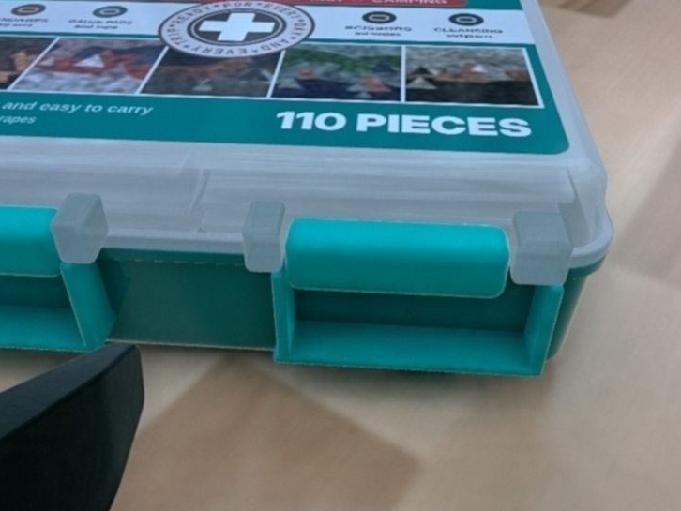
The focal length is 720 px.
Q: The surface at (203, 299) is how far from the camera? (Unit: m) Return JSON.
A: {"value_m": 0.13}
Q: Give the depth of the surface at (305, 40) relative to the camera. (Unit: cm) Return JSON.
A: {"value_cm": 16}
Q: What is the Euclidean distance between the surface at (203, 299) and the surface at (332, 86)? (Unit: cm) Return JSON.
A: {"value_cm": 5}
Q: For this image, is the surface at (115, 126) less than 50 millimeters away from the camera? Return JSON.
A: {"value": false}
